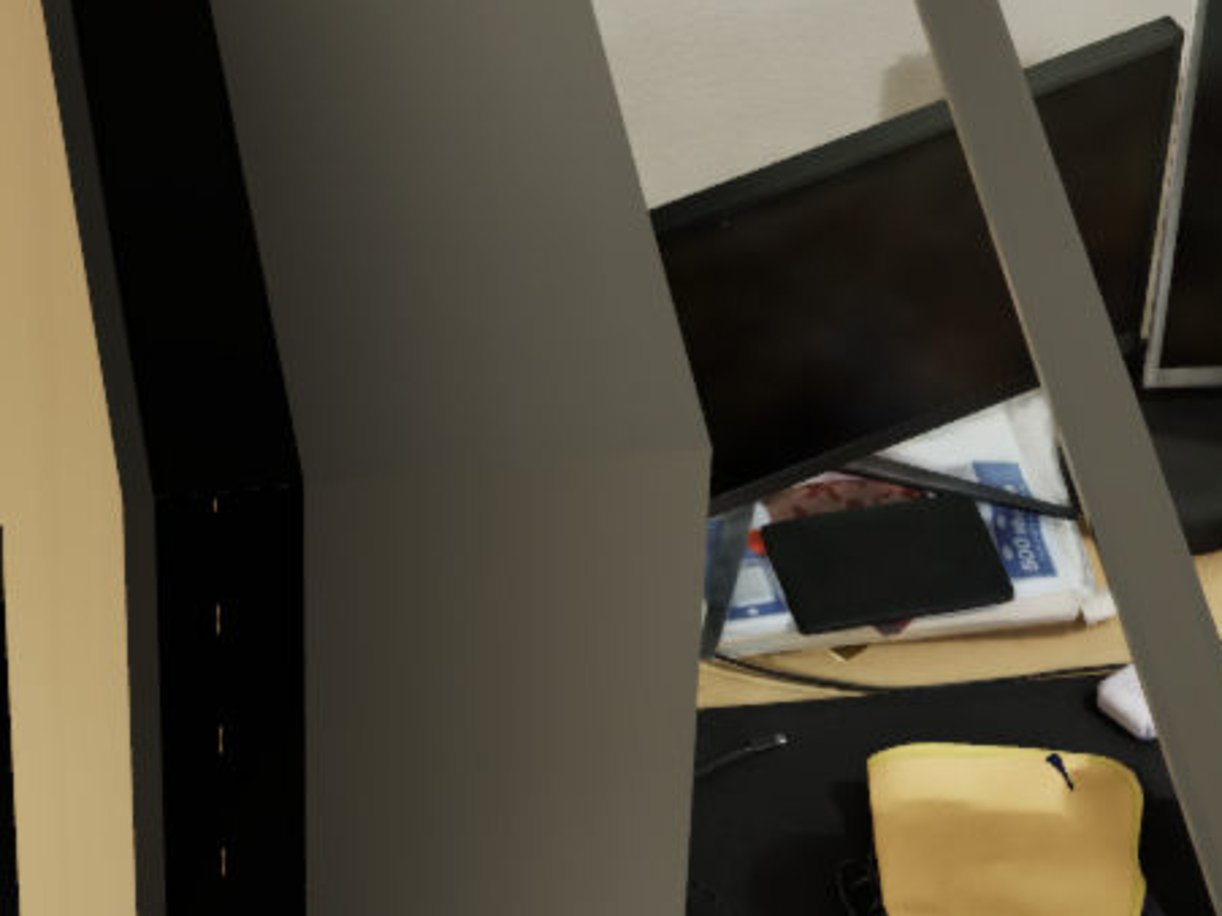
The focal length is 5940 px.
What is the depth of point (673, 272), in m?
4.080
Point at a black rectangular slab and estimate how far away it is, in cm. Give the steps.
Position in the image: (865, 548)
Endpoints: (777, 581), (995, 544)
Size in pixels = sqrt((995 - 777)**2 + (581 - 544)**2) = 221 px
Real size ~ 16.7 cm
Distance from the camera = focal length * real size / size in pixels = 5940 * 16.7 / 221 = 448.9 cm
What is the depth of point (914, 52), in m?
4.512
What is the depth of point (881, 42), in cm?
449.8
